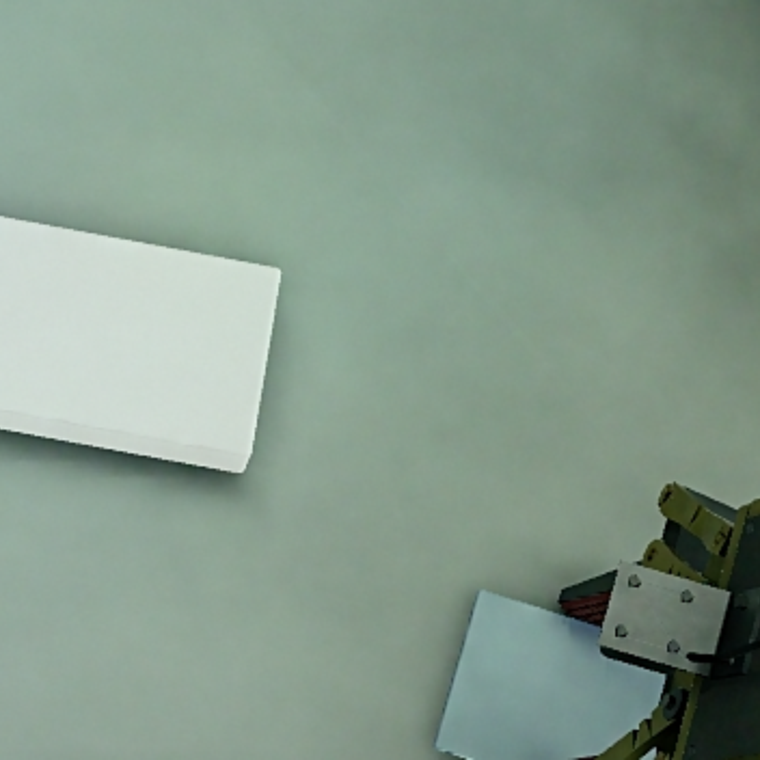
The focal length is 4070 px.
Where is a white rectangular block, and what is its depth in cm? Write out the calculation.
Position in the image: (152, 359)
Edge pixels: (89, 444), (127, 239)
Span in pixels = √((127 − 89)² + (444 − 239)²) = 208 px
True span ≈ 6.9 cm
Distance = focal length × true span / span in pixels = 4070 × 6.9 / 208 = 135.0 cm
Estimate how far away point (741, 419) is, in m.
1.371
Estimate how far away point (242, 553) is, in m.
1.348
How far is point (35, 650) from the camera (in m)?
1.335
